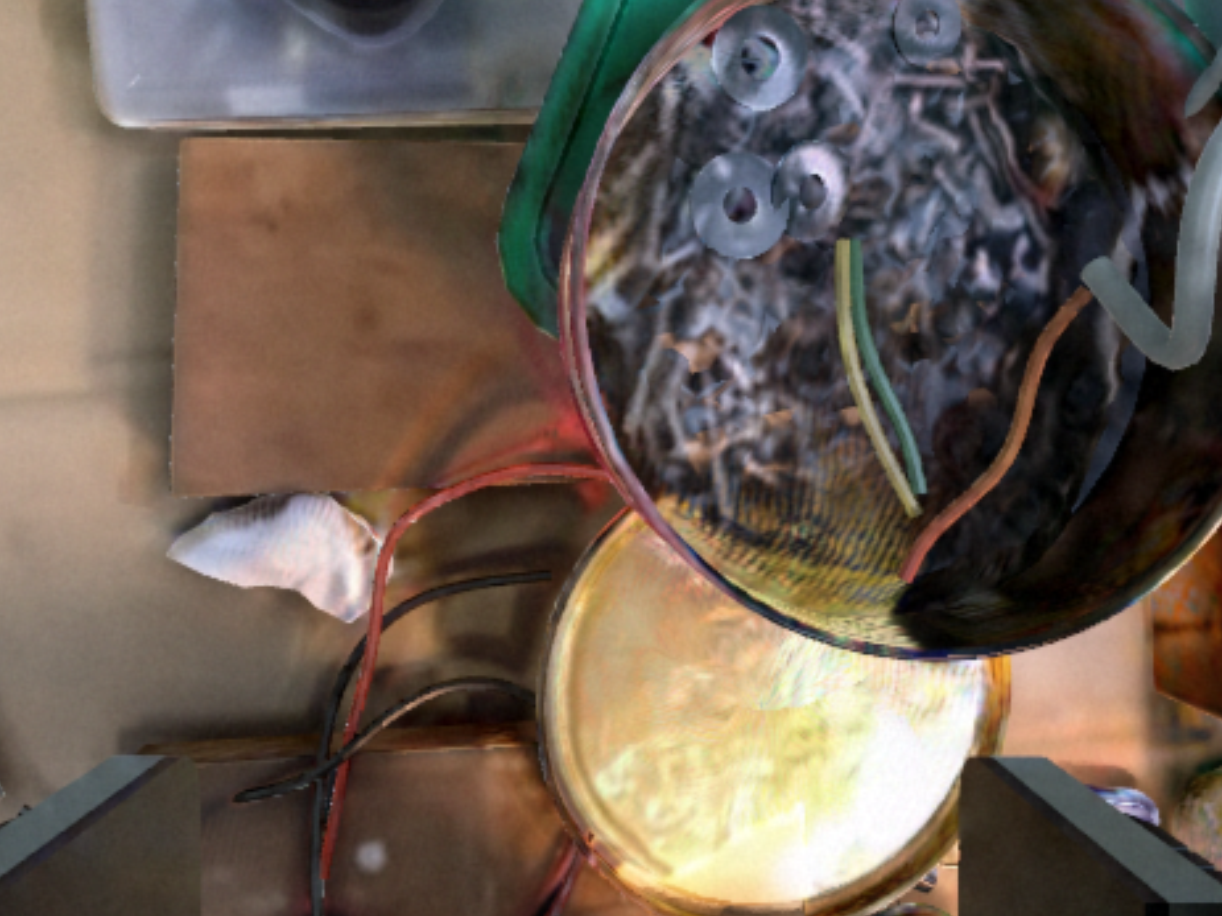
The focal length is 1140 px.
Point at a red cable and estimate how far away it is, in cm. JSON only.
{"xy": [376, 589], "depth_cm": 32.0}
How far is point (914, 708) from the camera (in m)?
0.353
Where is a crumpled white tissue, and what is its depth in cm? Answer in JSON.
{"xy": [328, 571], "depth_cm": 32.1}
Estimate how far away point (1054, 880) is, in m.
0.088
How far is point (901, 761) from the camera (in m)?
0.354
